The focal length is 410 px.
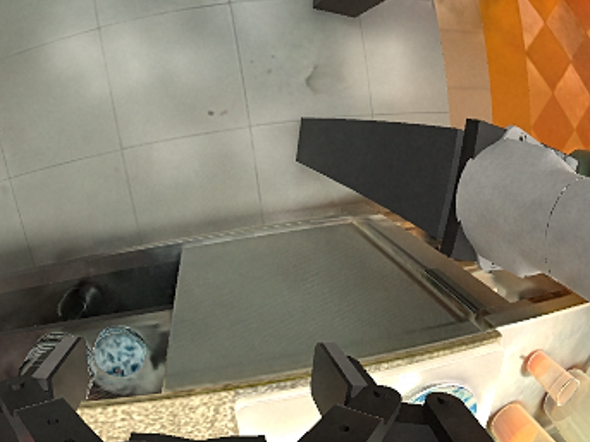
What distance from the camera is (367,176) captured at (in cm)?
74.4

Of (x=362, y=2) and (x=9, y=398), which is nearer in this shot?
(x=9, y=398)

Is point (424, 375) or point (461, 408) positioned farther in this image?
point (424, 375)

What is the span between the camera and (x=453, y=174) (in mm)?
490

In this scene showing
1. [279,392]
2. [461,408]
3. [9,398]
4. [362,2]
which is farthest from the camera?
[362,2]

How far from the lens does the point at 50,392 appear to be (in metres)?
0.093

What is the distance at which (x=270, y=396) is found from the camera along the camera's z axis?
479 millimetres

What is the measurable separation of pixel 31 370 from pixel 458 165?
1.627ft

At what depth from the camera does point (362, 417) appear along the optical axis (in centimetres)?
8.4

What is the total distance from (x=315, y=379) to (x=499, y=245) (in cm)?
36.6

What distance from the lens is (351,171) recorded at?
2.697ft

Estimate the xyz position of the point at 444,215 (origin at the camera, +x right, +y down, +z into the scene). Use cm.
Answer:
(19.1, -1.2, 50.2)

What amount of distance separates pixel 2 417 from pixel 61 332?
0.881 metres

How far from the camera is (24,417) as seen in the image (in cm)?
6.4

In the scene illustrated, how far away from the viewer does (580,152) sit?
145.5cm

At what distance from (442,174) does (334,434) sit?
18.82 inches

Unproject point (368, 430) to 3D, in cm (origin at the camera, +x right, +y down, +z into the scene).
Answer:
(1.7, 4.3, 7.8)
